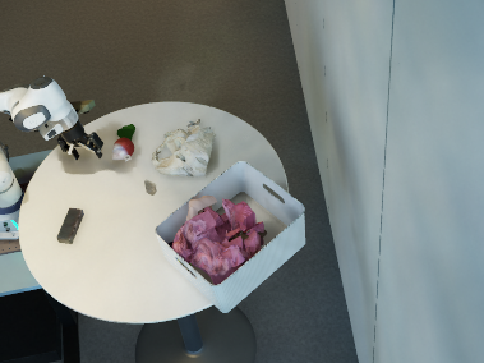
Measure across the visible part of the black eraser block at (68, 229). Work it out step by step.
Physical size: about 12.9 cm
Edge pixels: (63, 242), (78, 208)
Size in the image = sqrt((78 - 63)^2 + (242 - 208)^2) = 37 px
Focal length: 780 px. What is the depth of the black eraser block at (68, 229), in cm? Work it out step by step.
Distance = focal length * physical size / size in the image = 780 * 12.9 / 37 = 271.9 cm
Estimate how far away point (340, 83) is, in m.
2.612
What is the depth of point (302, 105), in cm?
429.0
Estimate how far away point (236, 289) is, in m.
2.257
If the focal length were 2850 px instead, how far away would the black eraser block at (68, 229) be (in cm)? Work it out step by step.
Distance = focal length * physical size / size in the image = 2850 * 12.9 / 37 = 993.6 cm
